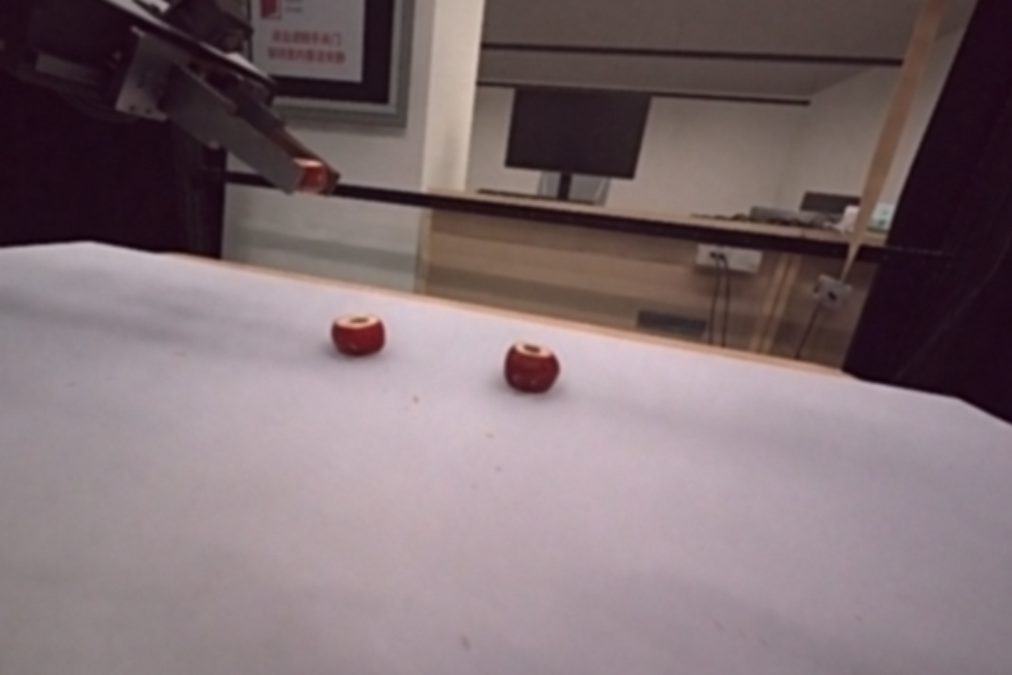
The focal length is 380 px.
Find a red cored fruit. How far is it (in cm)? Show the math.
Location: (537, 374)
Edges: (504, 363), (558, 373)
Size in the image = sqrt((558 - 504)^2 + (373 - 363)^2) = 55 px
True size ≈ 2.9 cm
Distance = focal length * true size / size in the image = 380 * 2.9 / 55 = 20.0 cm
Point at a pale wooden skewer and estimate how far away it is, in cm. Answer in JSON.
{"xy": [876, 183], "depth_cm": 7.0}
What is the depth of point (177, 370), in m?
0.186
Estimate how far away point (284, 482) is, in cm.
12.6
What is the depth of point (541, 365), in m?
0.199
